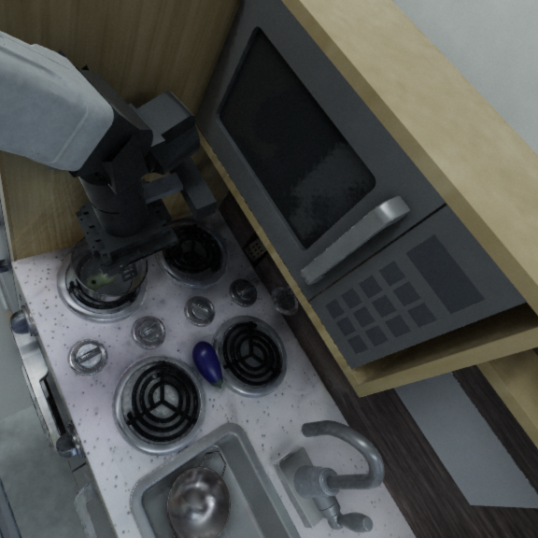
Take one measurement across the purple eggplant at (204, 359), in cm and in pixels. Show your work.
Real span ≈ 6.8 cm
Opposite edges: (199, 342), (214, 386)
Apparent span = √((214 - 199)² + (386 - 342)²) = 46 px
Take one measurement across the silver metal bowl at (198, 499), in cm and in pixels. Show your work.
Real span ≈ 8.9 cm
Opposite edges: (168, 494), (228, 494)
Apparent span = 228 - 168 = 60 px
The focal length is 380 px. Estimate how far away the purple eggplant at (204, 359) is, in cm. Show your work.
Depth = focal length × real span / apparent span = 380 × 6.8 / 46 = 56.2 cm
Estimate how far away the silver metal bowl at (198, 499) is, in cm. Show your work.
Depth = focal length × real span / apparent span = 380 × 8.9 / 60 = 56.4 cm
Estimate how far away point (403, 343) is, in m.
0.322
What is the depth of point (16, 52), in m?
0.194
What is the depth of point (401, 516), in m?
0.583
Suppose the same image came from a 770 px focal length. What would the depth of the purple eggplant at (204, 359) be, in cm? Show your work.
Depth = focal length × real span / apparent span = 770 × 6.8 / 46 = 113.8 cm
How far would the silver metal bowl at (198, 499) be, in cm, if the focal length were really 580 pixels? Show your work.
Depth = focal length × real span / apparent span = 580 × 8.9 / 60 = 86.0 cm
